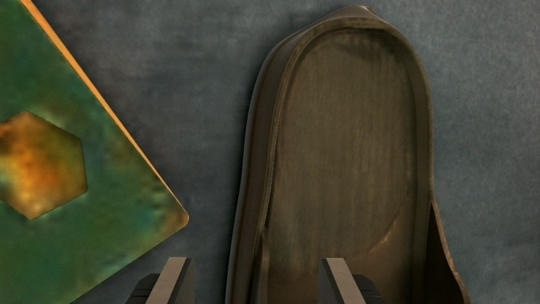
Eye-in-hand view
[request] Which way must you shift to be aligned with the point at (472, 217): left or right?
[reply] right
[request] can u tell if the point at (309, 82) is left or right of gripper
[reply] right
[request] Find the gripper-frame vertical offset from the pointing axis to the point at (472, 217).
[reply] 1.0 inches down
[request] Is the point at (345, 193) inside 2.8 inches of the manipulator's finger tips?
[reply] nope
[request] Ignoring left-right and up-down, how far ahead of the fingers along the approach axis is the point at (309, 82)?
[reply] roughly 4.1 inches
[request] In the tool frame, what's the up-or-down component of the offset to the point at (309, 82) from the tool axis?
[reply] 2.3 inches up
